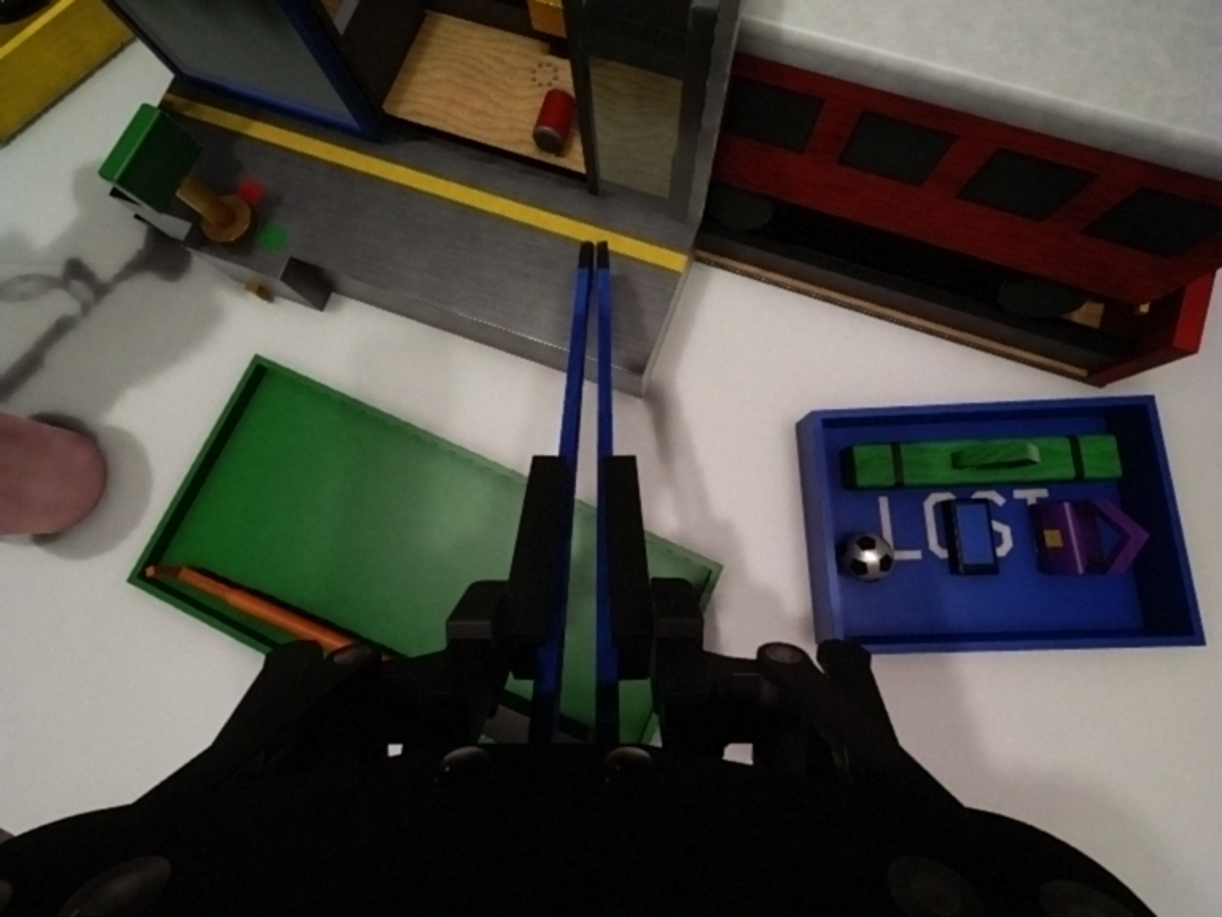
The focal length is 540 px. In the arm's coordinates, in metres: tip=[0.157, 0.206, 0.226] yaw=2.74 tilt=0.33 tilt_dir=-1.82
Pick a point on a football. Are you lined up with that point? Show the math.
Football: at (864, 556)
Spot straight below the gripper: (614, 582)
Gap right in the image ~ 0.107 m
Gap up in the image ~ 0.013 m
Image right, in the arm's axes = (cos(yaw), sin(yaw)) = (cos(2.74), sin(2.74)) = (-0.920, 0.391)
Image up, in the arm's axes = (-sin(yaw), cos(yaw)) = (-0.391, -0.920)
Move = gap right * image right + gap up * image up = 0.107 * (-0.920, 0.391) + 0.013 * (-0.391, -0.920) = (-0.104, 0.030) m
Target = tip + move = (0.157, 0.206) + (-0.104, 0.030) = (0.053, 0.236) m
Distance to move = sqrt((-0.104)**2 + 0.030**2) = 0.108 m
Lined up (within 0.02 m)? 0.108 >= 0.02, so no
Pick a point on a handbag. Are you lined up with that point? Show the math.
Handbag: at (1065, 526)
Spot straight below the gripper: (614, 582)
Gap right in the image ~ 0.194 m
Gap up in the image ~ 0.026 m
Image right, in the arm's axes = (cos(yaw), sin(yaw)) = (cos(2.74), sin(2.74)) = (-0.920, 0.391)
Image up, in the arm's axes = (-sin(yaw), cos(yaw)) = (-0.391, -0.920)
Move = gap right * image right + gap up * image up = 0.194 * (-0.920, 0.391) + 0.026 * (-0.391, -0.920) = (-0.189, 0.052) m
Target = tip + move = (0.157, 0.206) + (-0.189, 0.052) = (-0.032, 0.258) m
Distance to move = sqrt((-0.189)**2 + 0.052**2) = 0.196 m
Lined up (within 0.02 m)? 0.196 >= 0.02, so no
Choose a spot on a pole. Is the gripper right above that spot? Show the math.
Pole: at (282, 616)
Spot straight below the gripper: (614, 582)
Gap right in the image ~ -0.150 m
Gap up in the image ~ -0.015 m
Image right, in the arm's axes = (cos(yaw), sin(yaw)) = (cos(2.74), sin(2.74)) = (-0.920, 0.391)
Image up, in the arm's axes = (-sin(yaw), cos(yaw)) = (-0.391, -0.920)
Move = gap right * image right + gap up * image up = -0.150 * (-0.920, 0.391) + (-0.015) * (-0.391, -0.920) = (0.144, -0.045) m
Target = tip + move = (0.157, 0.206) + (0.144, -0.045) = (0.301, 0.161) m
Distance to move = sqrt(0.144**2 + (-0.045)**2) = 0.151 m
Lined up (within 0.02 m)? 0.151 >= 0.02, so no
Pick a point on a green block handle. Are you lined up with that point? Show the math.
Green block handle: at (153, 137)
Spot straight below the gripper: (614, 582)
Gap right in the image ~ -0.174 m
Gap up in the image ~ 0.172 m
Image right, in the arm's axes = (cos(yaw), sin(yaw)) = (cos(2.74), sin(2.74)) = (-0.920, 0.391)
Image up, in the arm's axes = (-sin(yaw), cos(yaw)) = (-0.391, -0.920)
Move = gap right * image right + gap up * image up = -0.174 * (-0.920, 0.391) + 0.172 * (-0.391, -0.920) = (0.093, -0.226) m
Target = tip + move = (0.157, 0.206) + (0.093, -0.226) = (0.250, -0.020) m
Distance to move = sqrt(0.093**2 + (-0.226)**2) = 0.244 m
Lined up (within 0.02 m)? 0.244 >= 0.02, so no
